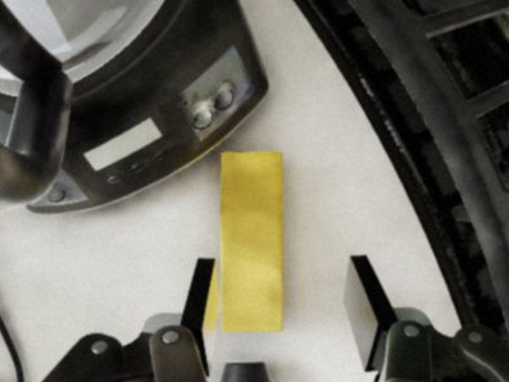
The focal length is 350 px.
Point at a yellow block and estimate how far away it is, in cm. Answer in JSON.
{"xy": [250, 195], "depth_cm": 15.5}
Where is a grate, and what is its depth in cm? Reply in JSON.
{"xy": [440, 118], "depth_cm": 15.1}
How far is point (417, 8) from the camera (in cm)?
19.6
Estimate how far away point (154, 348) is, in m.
0.080
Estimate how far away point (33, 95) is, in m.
0.114
